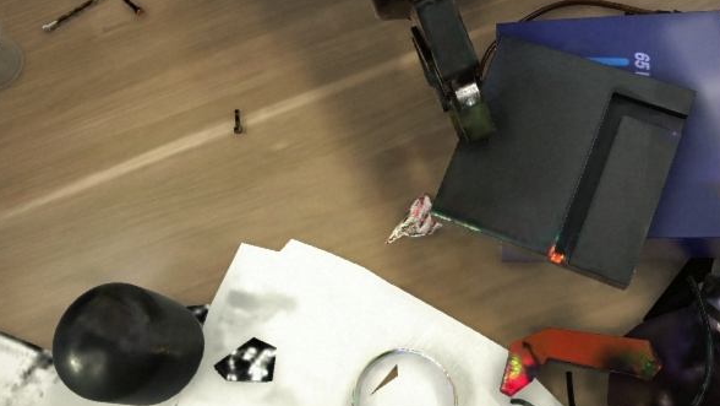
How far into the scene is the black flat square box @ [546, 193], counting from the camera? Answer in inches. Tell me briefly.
20.1 in.
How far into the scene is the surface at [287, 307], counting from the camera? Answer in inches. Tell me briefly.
24.6 in.
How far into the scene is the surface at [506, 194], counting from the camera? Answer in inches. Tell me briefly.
20.3 in.
